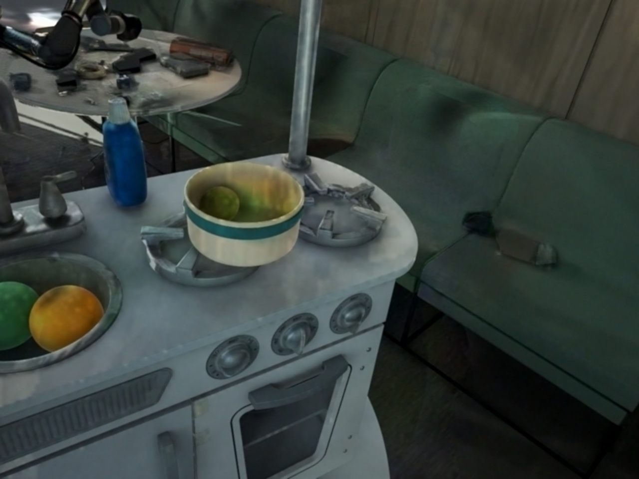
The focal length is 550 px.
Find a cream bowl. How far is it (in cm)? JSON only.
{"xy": [278, 198], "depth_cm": 63.8}
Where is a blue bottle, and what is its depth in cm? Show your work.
Position in the image: (123, 174)
Endpoints: (119, 124), (129, 206)
Span in the image = √((129 − 119)² + (206 − 124)²) = 83 px
True span ≈ 9.9 cm
Depth = focal length × true span ÷ span in the image = 550 × 9.9 ÷ 83 = 65.6 cm
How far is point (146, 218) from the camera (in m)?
0.667
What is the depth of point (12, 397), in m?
0.447
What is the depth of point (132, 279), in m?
0.576
